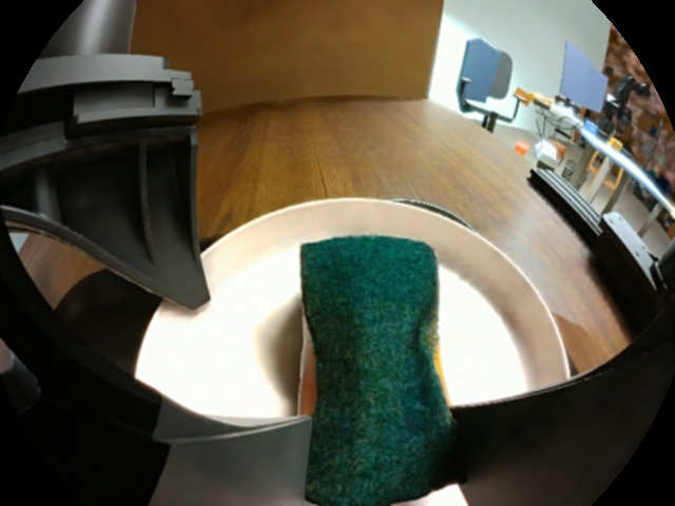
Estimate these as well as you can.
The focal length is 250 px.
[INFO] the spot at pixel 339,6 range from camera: 0.289m
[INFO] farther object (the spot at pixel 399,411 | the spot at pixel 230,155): the spot at pixel 230,155
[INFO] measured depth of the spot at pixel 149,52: 0.258m
